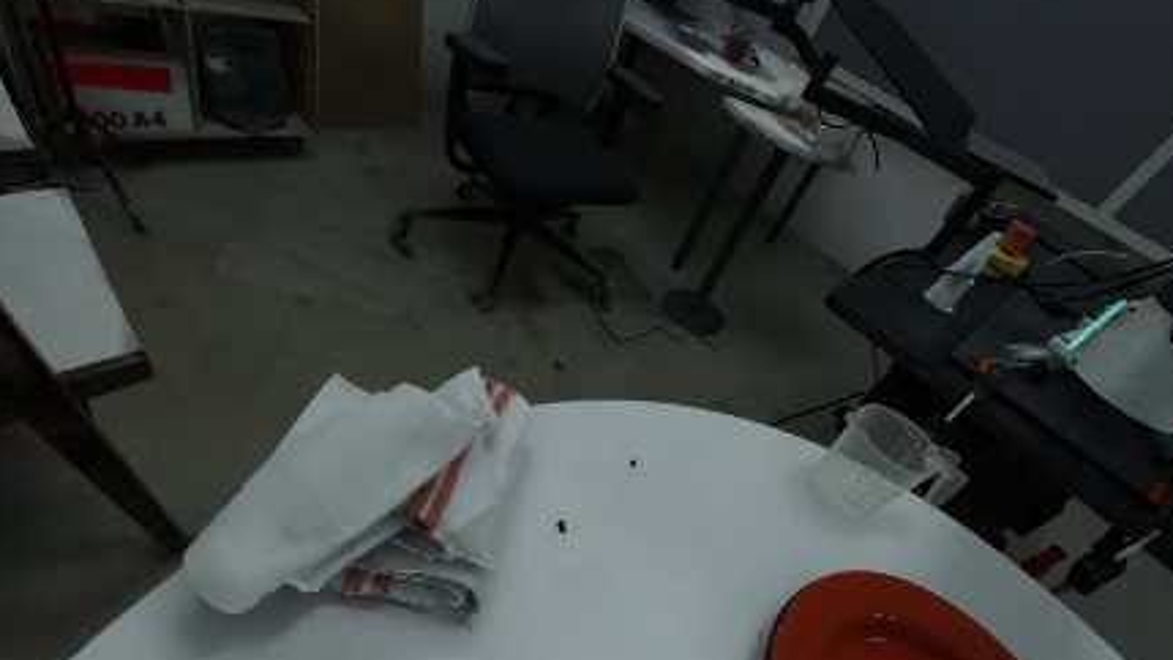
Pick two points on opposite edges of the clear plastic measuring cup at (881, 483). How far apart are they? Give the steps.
Actual size ≈ 10.3 cm
Edge pixels: (857, 517), (919, 431)
Size in the image = √((919 - 857)² + (517 - 431)²) = 106 px
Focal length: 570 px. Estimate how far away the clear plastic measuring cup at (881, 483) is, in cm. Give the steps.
Distance from the camera = focal length × actual size / size in the image = 570 × 10.3 / 106 = 55.4 cm
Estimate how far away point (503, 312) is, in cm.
177.4
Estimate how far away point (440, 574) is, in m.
0.338
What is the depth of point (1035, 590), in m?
0.564
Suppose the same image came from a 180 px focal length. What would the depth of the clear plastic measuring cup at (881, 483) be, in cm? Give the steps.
Distance from the camera = focal length × actual size / size in the image = 180 × 10.3 / 106 = 17.5 cm
